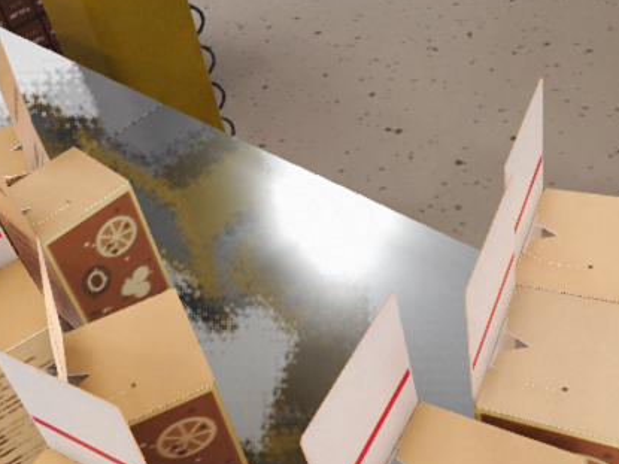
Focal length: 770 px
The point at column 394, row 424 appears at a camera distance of 31.5 centimetres.
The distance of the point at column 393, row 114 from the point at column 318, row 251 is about 149.8 centimetres.
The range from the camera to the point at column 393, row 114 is 202.0 centimetres.
